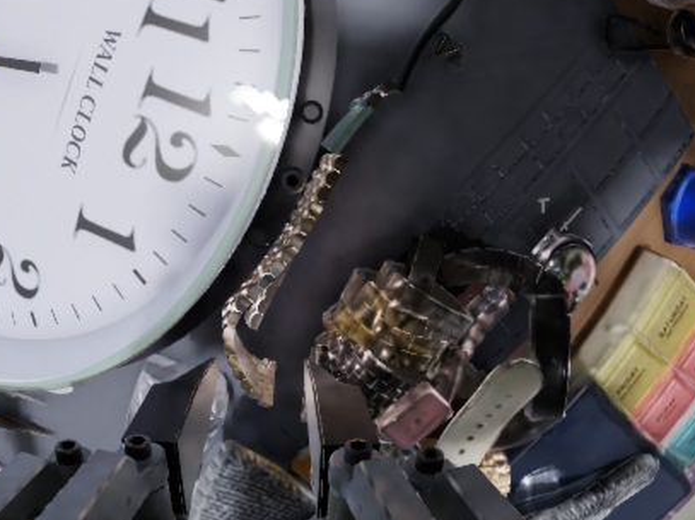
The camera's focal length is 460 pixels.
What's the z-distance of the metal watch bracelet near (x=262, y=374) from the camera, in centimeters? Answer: 15.5 cm.
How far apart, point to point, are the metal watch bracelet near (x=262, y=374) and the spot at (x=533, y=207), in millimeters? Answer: 117 mm.
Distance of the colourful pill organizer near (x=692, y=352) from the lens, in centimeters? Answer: 15.8 cm.
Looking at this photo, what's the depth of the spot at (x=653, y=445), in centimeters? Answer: 16.7 cm.
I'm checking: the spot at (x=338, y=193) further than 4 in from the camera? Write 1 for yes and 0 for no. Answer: 1
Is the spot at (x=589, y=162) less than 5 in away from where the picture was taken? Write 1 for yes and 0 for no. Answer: 0
